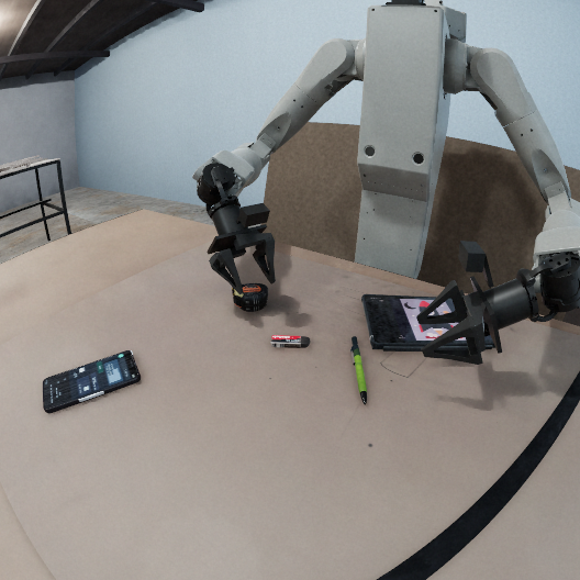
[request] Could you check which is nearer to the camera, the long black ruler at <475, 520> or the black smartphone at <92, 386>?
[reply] long black ruler
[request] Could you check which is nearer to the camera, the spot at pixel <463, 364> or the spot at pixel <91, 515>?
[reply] spot at pixel <91, 515>
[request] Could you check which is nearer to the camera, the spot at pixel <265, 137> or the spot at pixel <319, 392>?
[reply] spot at pixel <319, 392>
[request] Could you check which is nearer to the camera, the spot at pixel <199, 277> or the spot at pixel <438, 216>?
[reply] spot at pixel <199, 277>
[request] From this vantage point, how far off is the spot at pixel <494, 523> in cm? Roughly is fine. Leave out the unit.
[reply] 22
